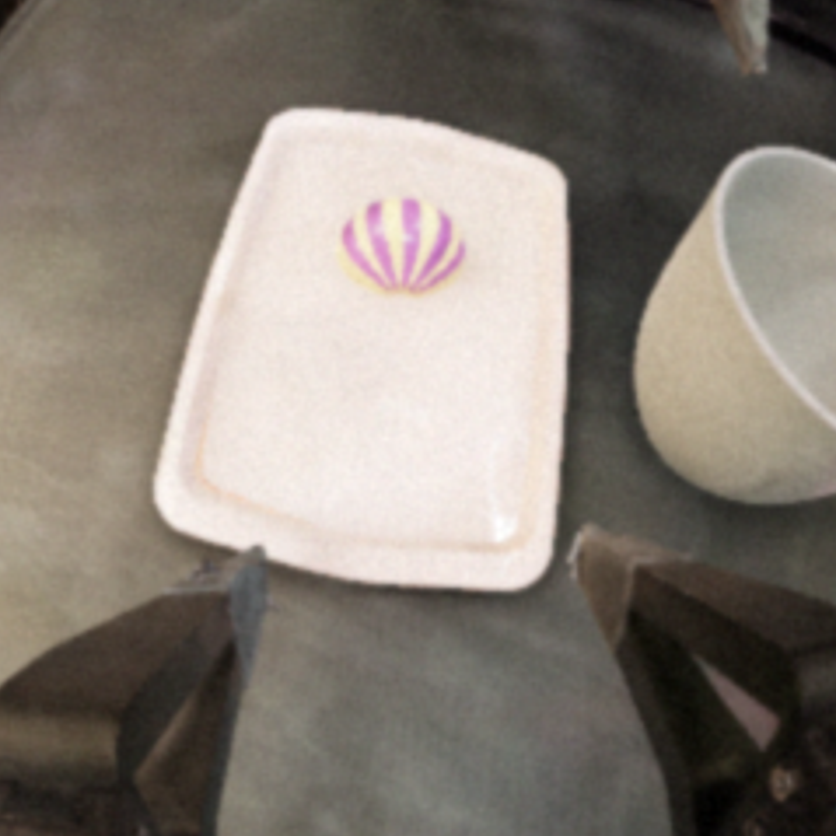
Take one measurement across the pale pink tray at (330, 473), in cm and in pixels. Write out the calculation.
Physical size: about 15.1 cm
Edge pixels: (199, 304), (562, 395)
Size in pixels = sqrt((562 - 199)^2 + (395 - 304)^2) = 374 px
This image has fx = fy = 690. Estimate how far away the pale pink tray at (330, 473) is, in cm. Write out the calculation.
Distance from the camera = focal length * physical size / size in pixels = 690 * 15.1 / 374 = 27.9 cm
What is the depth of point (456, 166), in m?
0.317
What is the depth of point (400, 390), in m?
0.274
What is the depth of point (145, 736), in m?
0.081
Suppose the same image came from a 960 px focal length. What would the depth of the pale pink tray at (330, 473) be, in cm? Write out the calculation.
Distance from the camera = focal length * physical size / size in pixels = 960 * 15.1 / 374 = 38.8 cm
